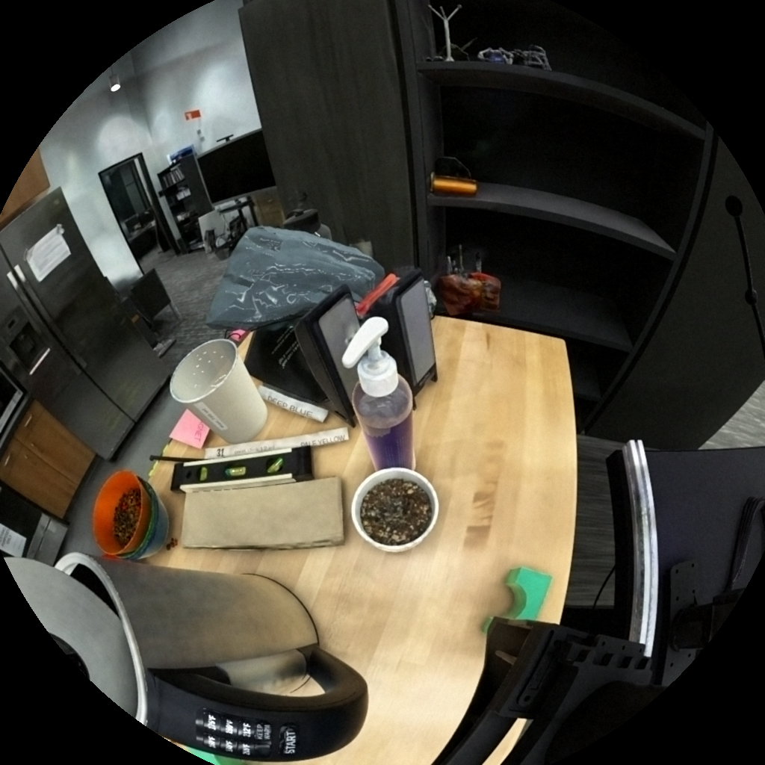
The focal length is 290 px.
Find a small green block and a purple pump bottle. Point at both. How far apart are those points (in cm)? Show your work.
Small green block: at (530, 592), depth: about 19.2 cm
Purple pump bottle: at (389, 431), depth: about 22.1 cm
Gap in the image plane: about 20.4 cm
Depth gap = 22.1 - 19.2 = 2.9 cm
Distance = sqrt(gap in the image plane^2 + depth gap^2) = sqrt(20.4^2 + 2.9^2) = 20.6 cm
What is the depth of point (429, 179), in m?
0.739
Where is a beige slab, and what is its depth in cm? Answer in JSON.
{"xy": [293, 514], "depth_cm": 28.8}
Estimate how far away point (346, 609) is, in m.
0.230
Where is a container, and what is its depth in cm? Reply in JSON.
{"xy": [234, 400], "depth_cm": 31.2}
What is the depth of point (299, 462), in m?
0.330
